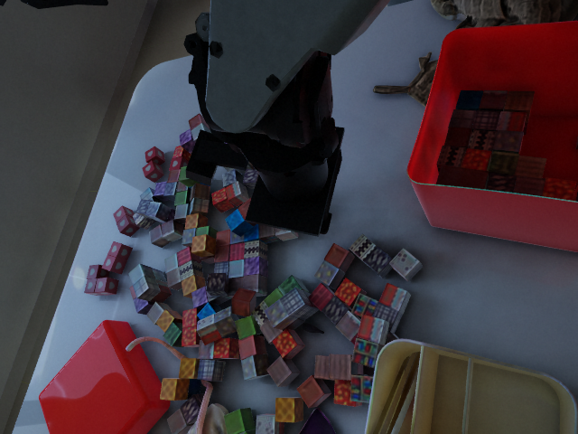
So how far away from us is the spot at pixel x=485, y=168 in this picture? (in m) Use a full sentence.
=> The distance between the camera and the spot at pixel x=485, y=168 comes out to 0.325 m.
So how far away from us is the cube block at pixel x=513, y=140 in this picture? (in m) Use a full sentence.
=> The distance between the camera and the cube block at pixel x=513, y=140 comes out to 0.323 m.
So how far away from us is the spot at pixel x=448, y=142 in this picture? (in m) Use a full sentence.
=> The distance between the camera and the spot at pixel x=448, y=142 comes out to 0.348 m.
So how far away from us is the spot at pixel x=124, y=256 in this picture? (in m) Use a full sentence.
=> The distance between the camera and the spot at pixel x=124, y=256 comes out to 0.531 m.
